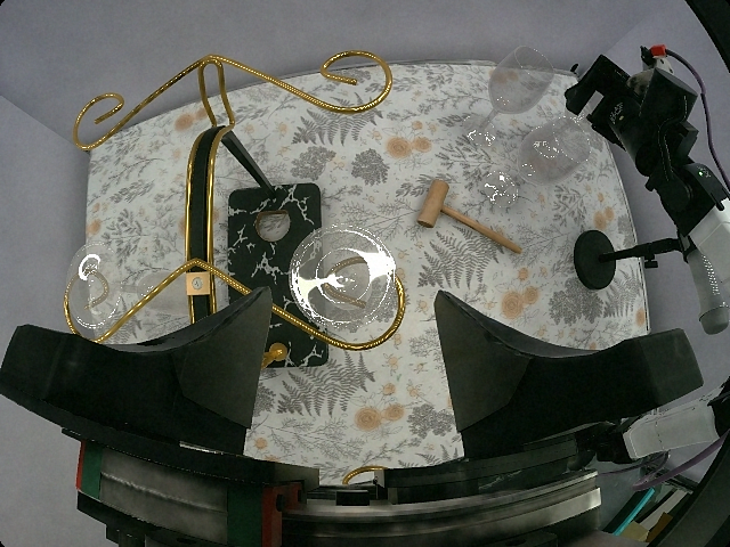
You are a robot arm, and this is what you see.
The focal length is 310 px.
A string stretched from the black round stand at 593,269 to the wine glass rack at 309,337 would measure 50.7 centimeters.
As the crow flies, pixel 345,336 to the wooden mallet at 435,190 is 25.3 centimeters.
The range from the camera to the wine glass rack at 309,337 is 42.3 centimeters.
The image puts the black round stand at 593,269 at a depth of 46.6 centimeters.
The z-distance from the camera to the wooden mallet at 435,190 is 44.6 centimeters.
Pixel 501,254 sits 47.4 centimeters from the camera.
Relative to the camera, pixel 199,129 sits at a depth of 45.5 centimeters.
From where the picture was taken, pixel 293,401 is about 43.2 centimeters away.
